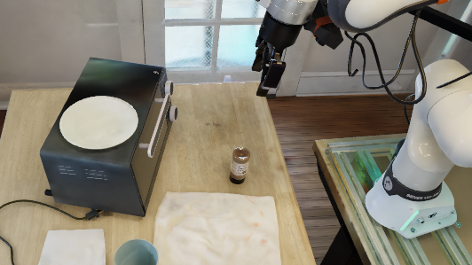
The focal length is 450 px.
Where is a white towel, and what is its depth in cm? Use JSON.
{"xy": [242, 251], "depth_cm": 106.5}
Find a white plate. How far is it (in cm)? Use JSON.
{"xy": [82, 123], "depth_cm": 102.0}
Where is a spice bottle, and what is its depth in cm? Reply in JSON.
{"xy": [239, 167], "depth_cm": 113.7}
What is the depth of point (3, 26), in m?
2.298
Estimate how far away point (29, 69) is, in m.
2.518
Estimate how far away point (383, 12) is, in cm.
68.8
